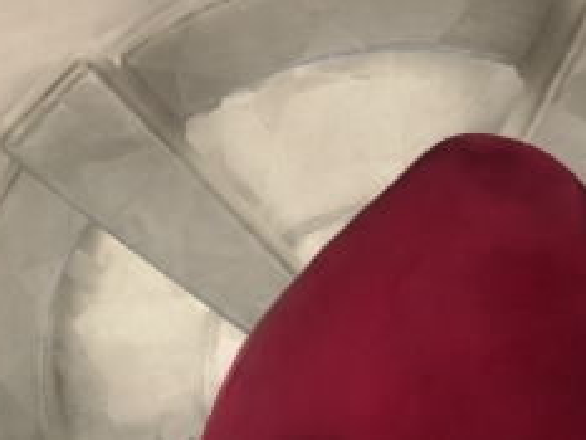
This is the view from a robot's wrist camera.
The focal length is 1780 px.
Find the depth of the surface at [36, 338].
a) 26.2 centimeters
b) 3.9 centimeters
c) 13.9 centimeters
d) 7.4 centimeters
a) 26.2 centimeters
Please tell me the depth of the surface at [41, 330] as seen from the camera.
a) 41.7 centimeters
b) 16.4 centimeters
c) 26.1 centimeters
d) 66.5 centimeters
c) 26.1 centimeters
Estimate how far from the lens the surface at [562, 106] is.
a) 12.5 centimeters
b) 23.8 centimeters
b) 23.8 centimeters
